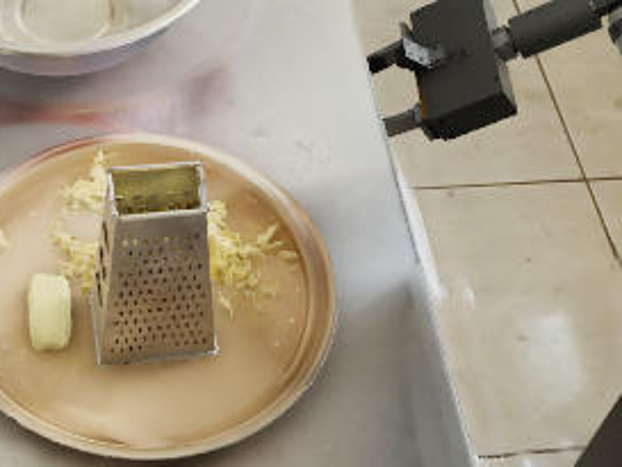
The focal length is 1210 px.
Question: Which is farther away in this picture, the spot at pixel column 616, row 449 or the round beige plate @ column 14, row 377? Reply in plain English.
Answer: The spot at pixel column 616, row 449 is further away.

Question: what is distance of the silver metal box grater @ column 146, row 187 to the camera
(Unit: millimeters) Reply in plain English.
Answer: The depth is 769 millimetres.

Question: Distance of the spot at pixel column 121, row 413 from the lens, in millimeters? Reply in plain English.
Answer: Its depth is about 818 millimetres.

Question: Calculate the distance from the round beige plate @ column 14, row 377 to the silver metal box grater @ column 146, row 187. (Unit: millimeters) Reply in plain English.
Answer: About 171 millimetres, straight-line.

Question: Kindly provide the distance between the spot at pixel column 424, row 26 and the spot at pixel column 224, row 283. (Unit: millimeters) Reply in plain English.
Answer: Somewhere around 548 millimetres.

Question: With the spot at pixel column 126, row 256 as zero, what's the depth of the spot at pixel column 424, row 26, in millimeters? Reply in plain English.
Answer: Approximately 578 millimetres.

